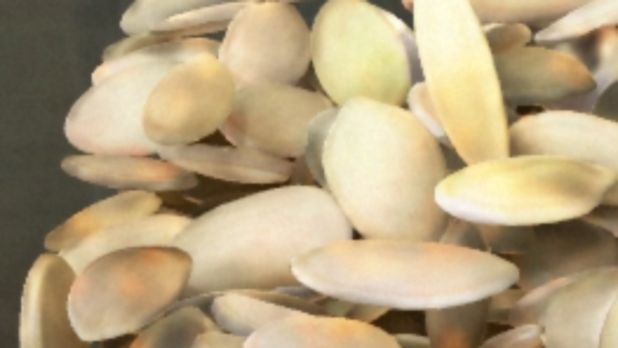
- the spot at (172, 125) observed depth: 33 cm
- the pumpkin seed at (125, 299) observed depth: 30 cm
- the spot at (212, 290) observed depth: 34 cm
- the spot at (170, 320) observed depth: 32 cm
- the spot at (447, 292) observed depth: 30 cm
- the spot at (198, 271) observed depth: 34 cm
